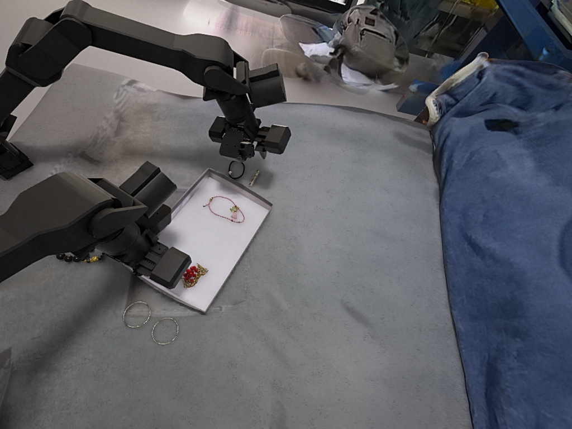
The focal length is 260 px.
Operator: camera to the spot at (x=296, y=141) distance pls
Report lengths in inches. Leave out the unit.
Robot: 32.0
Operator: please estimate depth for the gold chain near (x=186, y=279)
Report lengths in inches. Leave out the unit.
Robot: 22.0
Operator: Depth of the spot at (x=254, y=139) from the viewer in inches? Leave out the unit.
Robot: 22.1
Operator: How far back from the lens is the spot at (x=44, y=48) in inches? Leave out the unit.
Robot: 13.6
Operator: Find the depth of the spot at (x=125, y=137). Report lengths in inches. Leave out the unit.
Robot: 27.6
